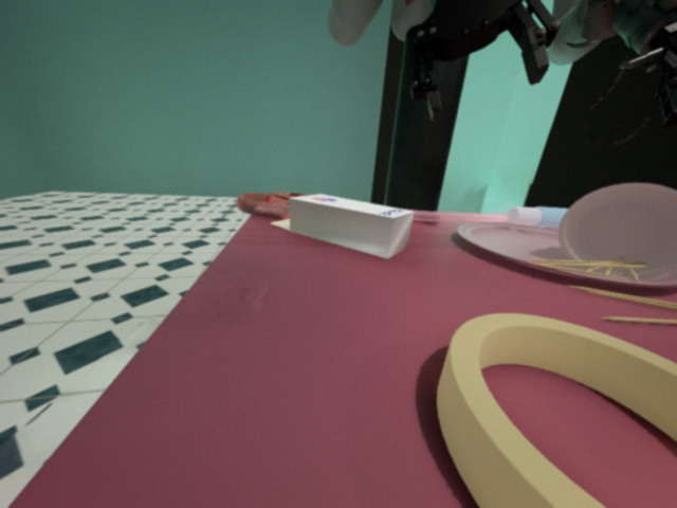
Point x=545, y=224 — depth, in centimeters? A rough figure will do. Number only.
Answer:
32
camera to the white glue box at x=331, y=213 distance pls
[centimeters] A rough figure will do. Number only.
Answer:
20
How far is point x=421, y=152 from me, looking through this camera, in centimeters? A rough figure will do. Number only.
Answer:
52
Is it the case that the beige tape roll at x=488, y=475 is closer to the camera than the plate at x=514, y=236? Yes or no?
Answer:
Yes.
Point x=431, y=47 or point x=613, y=393: which one is farther away from the camera?
Answer:
point x=431, y=47
